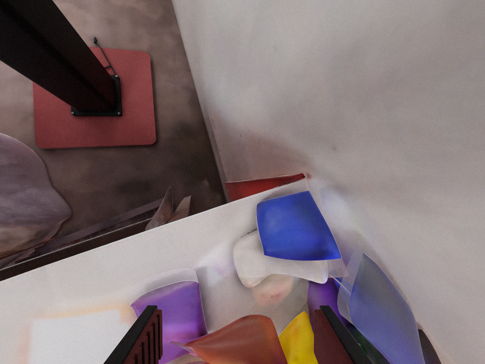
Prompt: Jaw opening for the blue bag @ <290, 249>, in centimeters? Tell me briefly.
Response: Maybe 5.3 cm.

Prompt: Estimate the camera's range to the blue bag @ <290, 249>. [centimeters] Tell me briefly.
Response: Roughly 12.6 cm.

